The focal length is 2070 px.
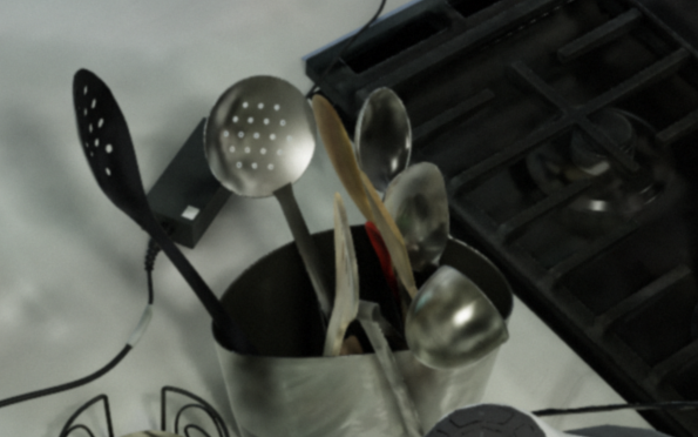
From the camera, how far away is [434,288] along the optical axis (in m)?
1.294

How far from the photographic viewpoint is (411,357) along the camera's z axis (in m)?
1.399

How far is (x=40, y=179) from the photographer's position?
169.7 cm

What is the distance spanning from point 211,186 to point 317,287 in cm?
22.6

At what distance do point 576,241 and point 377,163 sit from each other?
0.299 metres

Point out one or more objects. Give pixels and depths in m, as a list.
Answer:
- black stovetop grate (487, 227): 1.647 m
- black spoon (122, 195): 1.367 m
- steel ladle (444, 303): 1.286 m
- metal skimmer (291, 155): 1.444 m

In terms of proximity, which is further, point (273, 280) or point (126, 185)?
point (273, 280)

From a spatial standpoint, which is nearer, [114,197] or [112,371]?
[114,197]

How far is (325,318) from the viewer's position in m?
1.532

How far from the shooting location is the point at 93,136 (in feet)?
4.424

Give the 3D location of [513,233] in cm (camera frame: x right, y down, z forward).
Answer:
(13.0, 1.2, 163.3)

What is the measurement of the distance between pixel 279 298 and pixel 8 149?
1.121 ft

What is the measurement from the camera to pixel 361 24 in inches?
71.89

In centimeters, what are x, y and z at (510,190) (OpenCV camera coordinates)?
(13.5, -2.3, 172.7)

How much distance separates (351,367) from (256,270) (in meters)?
0.111

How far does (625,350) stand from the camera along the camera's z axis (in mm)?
1567

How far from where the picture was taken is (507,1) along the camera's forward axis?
181.2cm

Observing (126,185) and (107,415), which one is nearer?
(126,185)
